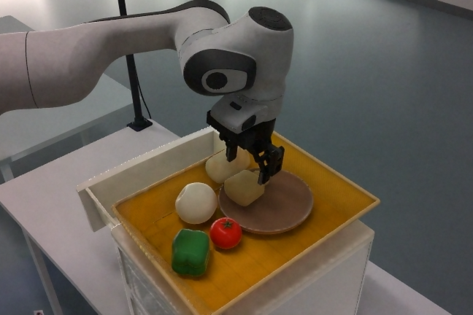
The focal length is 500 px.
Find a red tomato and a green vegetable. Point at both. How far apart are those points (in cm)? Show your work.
Red tomato: at (225, 237), depth ≈ 93.2 cm
Green vegetable: at (190, 259), depth ≈ 87.4 cm
Offset in the image plane ≈ 6.4 cm
Depth offset = 93.2 − 87.4 = 5.8 cm
Distance = √(offset in the image plane² + depth offset²) = √(6.4² + 5.8²) = 8.6 cm
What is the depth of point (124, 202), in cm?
98.2
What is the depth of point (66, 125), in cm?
186.2
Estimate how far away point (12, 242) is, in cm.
240.1
